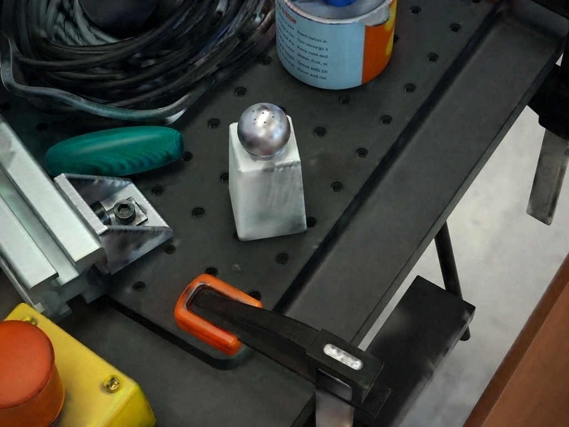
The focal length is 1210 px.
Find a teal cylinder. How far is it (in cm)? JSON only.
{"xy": [62, 157], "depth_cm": 60.3}
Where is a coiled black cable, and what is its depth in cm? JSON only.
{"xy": [105, 70], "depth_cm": 63.6}
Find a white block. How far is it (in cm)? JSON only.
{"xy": [253, 185], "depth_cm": 56.4}
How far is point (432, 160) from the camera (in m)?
0.641
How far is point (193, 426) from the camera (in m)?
0.560
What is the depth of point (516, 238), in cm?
146.3
